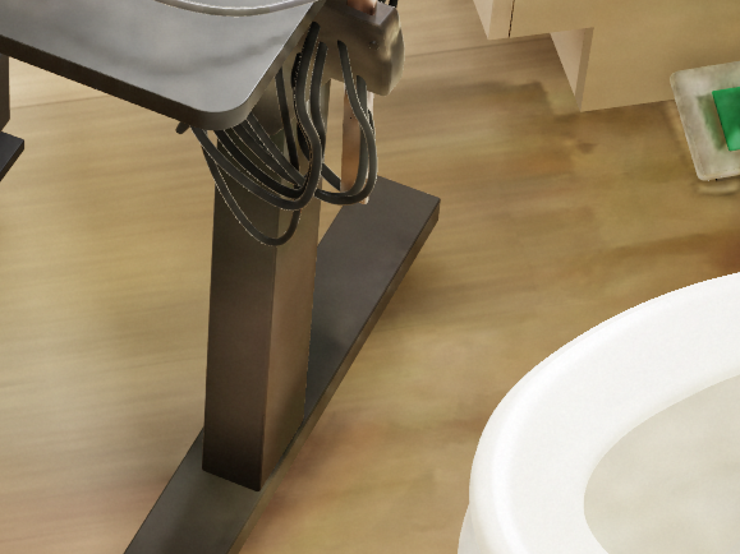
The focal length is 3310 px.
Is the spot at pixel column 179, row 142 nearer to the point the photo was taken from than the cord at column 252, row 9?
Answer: no
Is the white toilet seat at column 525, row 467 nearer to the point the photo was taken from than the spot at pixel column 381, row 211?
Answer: yes
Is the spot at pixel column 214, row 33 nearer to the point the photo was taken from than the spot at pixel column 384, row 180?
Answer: yes
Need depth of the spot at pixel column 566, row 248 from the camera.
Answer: Around 9.2 ft.
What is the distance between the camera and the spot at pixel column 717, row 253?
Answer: The spot at pixel column 717, row 253 sits about 9.2 ft away.
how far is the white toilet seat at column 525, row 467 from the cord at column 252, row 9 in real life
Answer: Around 1.2 ft, point to point.
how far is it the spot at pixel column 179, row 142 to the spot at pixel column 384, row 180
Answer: 0.7 ft
